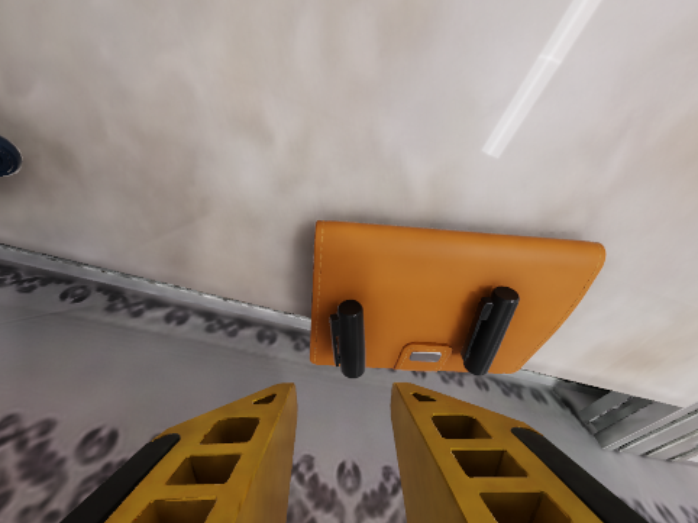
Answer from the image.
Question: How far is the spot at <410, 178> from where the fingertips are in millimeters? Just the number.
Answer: 76

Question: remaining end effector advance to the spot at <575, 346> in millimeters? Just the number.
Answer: 54

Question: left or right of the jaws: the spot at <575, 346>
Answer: right

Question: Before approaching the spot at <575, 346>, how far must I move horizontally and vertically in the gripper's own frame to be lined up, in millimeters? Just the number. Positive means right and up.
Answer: [125, -23]

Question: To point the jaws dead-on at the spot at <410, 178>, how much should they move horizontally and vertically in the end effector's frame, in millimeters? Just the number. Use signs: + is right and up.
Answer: [23, 64]

